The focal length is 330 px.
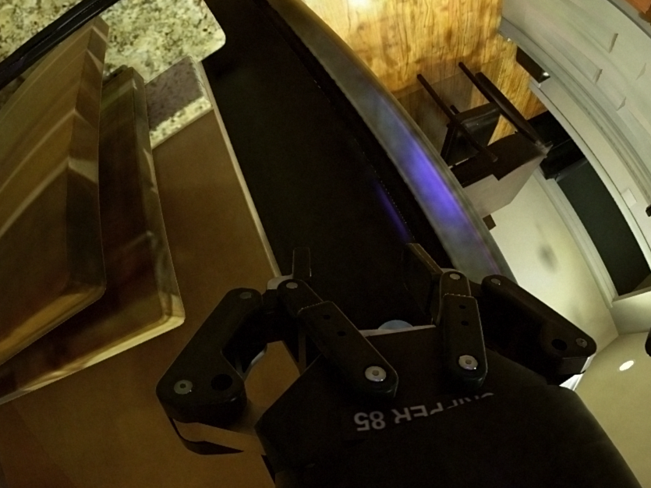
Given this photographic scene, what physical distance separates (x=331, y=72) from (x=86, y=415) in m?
0.462

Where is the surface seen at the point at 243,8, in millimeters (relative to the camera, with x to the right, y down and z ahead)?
(-121, -374, 411)

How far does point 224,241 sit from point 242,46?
288 mm

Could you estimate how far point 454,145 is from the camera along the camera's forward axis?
1.812m

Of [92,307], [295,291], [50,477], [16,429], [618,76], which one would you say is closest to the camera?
[295,291]

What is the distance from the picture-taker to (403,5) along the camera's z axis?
127.2 centimetres

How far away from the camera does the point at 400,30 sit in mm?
1416

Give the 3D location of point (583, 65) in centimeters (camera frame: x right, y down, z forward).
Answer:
(133.8, -90.1, 112.6)

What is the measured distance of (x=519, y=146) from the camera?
4.920 feet

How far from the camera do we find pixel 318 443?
0.062 meters

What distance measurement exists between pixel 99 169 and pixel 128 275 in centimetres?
12.0

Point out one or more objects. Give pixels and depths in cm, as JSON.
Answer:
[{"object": "steel fridge door", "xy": [475, 237], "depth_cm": 24.4}, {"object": "chair", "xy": [463, 140], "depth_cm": 180.1}]

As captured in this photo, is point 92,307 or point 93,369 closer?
point 92,307

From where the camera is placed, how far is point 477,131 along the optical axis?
1.763 meters

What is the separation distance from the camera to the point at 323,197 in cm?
28.0

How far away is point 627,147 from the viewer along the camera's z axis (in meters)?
1.118

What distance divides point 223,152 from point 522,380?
0.981 feet
